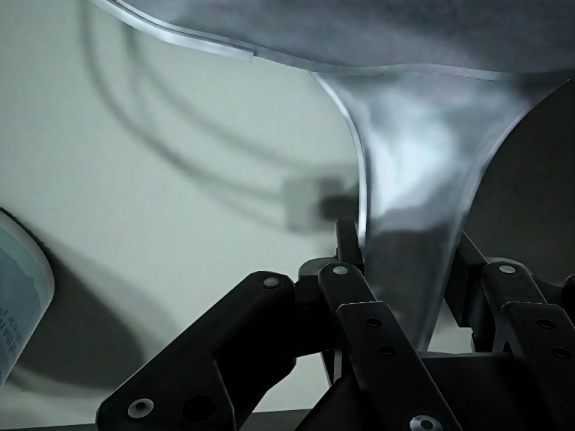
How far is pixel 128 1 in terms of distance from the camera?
0.102m

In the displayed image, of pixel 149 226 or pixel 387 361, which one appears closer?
pixel 387 361

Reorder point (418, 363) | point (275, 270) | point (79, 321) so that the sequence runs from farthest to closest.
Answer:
point (79, 321) > point (275, 270) > point (418, 363)

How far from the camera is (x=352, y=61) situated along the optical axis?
0.111m

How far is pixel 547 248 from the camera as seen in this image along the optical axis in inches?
8.31

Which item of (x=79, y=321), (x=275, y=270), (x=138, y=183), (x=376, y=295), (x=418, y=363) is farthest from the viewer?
(x=79, y=321)

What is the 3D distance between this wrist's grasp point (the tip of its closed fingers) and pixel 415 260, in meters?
0.015

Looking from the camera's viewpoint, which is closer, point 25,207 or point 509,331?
point 509,331

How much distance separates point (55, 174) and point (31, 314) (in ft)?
0.239

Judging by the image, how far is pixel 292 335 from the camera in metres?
0.117

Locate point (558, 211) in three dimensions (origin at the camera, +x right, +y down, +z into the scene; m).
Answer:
(0.119, -0.002, 0.198)

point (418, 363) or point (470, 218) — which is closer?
point (418, 363)

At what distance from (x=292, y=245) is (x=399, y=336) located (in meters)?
0.132

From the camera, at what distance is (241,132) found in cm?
18.1

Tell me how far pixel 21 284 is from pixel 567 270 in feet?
0.855

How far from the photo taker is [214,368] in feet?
0.285

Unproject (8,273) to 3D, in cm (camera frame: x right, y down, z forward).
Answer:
(-12.6, 2.6, 20.3)

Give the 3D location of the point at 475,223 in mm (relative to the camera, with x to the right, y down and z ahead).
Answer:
(85, 4, 204)

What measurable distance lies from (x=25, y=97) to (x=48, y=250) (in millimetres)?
84

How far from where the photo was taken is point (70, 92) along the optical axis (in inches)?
6.83

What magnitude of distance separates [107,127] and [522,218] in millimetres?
182

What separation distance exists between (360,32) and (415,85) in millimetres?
20

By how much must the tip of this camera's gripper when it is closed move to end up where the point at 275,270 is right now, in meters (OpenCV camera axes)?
(-0.045, 0.018, 0.062)

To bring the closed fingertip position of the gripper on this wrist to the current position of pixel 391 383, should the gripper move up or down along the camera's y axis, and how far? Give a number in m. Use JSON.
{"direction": "down", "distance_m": 0.018}

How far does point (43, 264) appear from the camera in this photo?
0.226 metres

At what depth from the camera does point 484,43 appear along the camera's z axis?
11.7 centimetres

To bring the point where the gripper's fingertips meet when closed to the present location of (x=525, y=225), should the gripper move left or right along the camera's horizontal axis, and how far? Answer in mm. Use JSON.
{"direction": "right", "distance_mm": 69}
